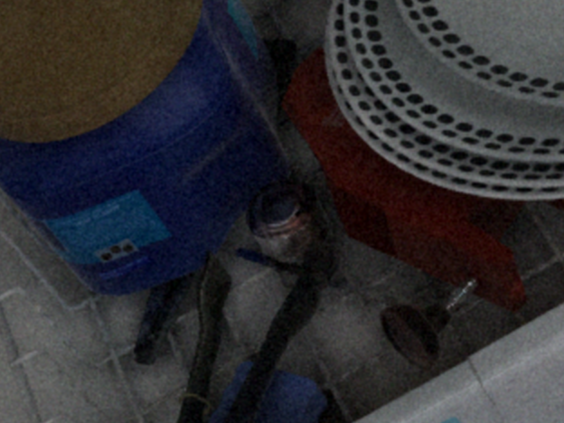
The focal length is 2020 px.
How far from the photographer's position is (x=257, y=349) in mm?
1122

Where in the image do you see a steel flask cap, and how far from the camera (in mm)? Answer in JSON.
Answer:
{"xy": [297, 217], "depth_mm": 1116}

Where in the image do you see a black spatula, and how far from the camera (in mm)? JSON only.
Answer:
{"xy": [165, 302], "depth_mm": 1154}

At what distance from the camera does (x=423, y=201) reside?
104.8 centimetres

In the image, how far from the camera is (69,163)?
1072 millimetres

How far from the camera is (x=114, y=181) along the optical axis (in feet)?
3.54

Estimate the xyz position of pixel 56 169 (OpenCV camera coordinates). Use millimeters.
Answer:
(-120, -23, 1074)

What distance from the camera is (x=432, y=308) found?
1.02m

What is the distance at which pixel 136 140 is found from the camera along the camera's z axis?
106.5cm

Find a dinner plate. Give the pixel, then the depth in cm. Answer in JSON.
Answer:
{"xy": [528, 194], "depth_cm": 100.6}

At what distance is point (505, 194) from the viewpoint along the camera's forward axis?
3.313 feet

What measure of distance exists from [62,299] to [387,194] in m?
0.23

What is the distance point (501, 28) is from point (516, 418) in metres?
0.23

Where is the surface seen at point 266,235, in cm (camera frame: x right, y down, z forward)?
(-0.9, 1.4, 112.1)

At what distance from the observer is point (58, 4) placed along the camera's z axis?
3.598 feet

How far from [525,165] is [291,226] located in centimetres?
15.7
